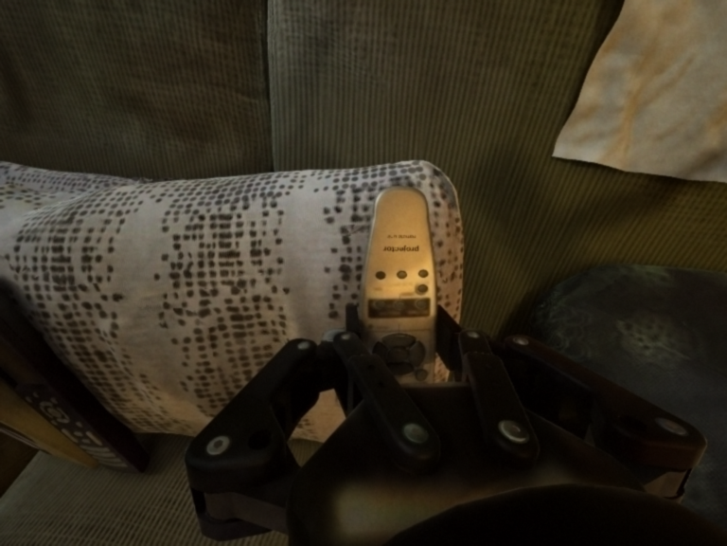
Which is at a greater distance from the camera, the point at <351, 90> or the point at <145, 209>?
point at <351, 90>
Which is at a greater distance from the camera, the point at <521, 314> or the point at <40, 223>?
point at <521, 314>
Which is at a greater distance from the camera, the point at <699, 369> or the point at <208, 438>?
point at <699, 369>
